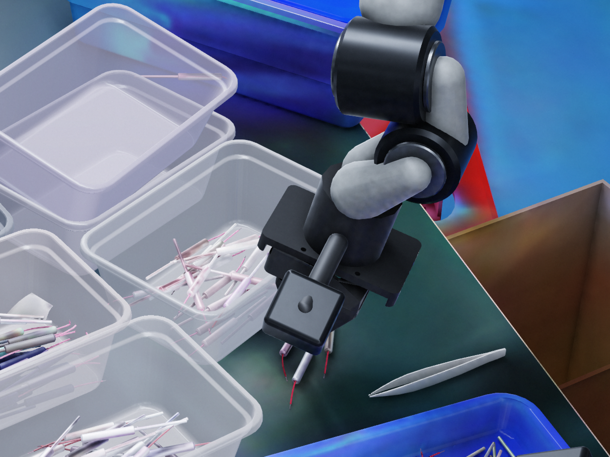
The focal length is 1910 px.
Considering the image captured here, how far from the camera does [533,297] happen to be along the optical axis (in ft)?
6.955

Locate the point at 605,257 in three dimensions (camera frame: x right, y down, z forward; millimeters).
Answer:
(332, 32, 2111)

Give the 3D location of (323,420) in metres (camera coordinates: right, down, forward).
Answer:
(0.013, 0.135, 1.341)

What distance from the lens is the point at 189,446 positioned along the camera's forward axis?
128.3 cm

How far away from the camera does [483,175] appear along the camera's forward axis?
2251mm

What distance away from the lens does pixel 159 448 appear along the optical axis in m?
1.281

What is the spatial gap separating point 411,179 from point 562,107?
1.916 meters

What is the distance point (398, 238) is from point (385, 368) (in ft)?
0.367

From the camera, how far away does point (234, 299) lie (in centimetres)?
142.1

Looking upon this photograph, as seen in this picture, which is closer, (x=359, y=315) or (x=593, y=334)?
(x=359, y=315)

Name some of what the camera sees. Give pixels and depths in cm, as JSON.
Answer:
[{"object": "cylindrical component", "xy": [299, 372], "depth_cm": 137.1}, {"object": "metal tweezers", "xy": [429, 380], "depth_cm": 137.0}, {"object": "cylindrical components", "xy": [202, 265], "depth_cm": 145.8}]

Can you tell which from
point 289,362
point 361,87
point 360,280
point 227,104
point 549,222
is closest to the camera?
point 361,87

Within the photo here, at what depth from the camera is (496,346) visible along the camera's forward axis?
55.72 inches

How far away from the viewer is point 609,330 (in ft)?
7.039

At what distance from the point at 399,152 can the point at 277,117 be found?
0.430 m

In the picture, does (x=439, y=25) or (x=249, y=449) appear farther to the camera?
(x=439, y=25)

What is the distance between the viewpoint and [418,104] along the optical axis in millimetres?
1197

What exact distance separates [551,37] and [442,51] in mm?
2082
